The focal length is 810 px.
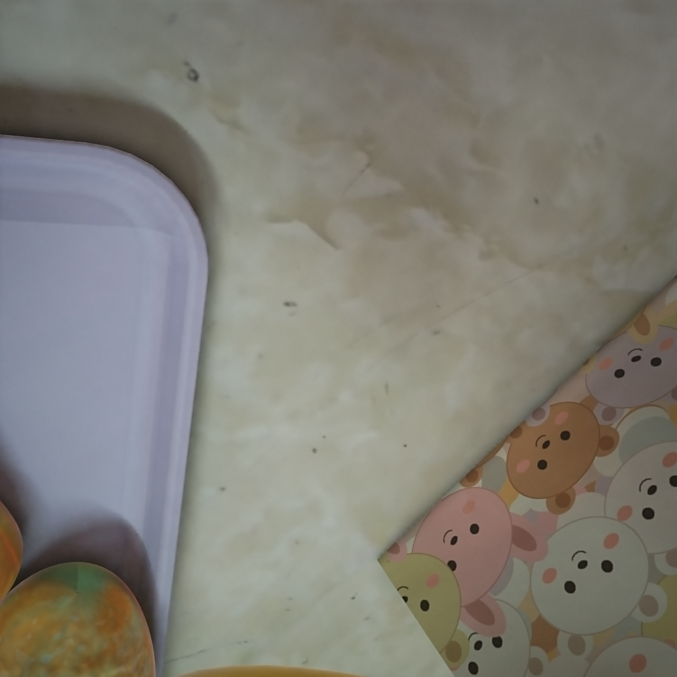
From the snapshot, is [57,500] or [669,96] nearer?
[57,500]

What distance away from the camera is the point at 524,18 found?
25.1 cm

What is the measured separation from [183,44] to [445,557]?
20.2 centimetres

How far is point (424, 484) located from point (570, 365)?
0.246ft

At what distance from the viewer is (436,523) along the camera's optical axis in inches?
12.56

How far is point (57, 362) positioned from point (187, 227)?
57mm

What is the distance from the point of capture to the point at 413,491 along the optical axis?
31.8 centimetres

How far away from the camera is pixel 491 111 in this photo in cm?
26.0

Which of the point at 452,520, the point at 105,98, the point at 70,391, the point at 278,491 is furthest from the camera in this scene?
the point at 452,520

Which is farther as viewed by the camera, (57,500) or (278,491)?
(278,491)

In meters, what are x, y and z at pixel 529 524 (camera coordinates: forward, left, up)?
(0.292, -0.069, -0.067)

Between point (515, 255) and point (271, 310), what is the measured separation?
9.1cm

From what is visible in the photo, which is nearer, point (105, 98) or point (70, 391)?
point (105, 98)

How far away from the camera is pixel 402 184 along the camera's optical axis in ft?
0.850

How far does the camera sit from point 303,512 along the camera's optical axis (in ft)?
0.988

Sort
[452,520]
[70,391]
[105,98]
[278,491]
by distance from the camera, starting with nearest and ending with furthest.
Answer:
[105,98], [70,391], [278,491], [452,520]

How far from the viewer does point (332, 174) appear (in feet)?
0.815

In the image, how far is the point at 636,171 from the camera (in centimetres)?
29.3

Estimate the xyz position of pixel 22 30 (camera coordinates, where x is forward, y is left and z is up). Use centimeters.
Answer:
(20.1, 7.8, 7.6)

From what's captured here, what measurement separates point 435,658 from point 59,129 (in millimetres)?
278

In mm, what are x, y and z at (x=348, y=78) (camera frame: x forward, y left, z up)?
(237, -3, 76)

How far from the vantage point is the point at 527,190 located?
0.913 feet

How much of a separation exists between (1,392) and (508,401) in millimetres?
184
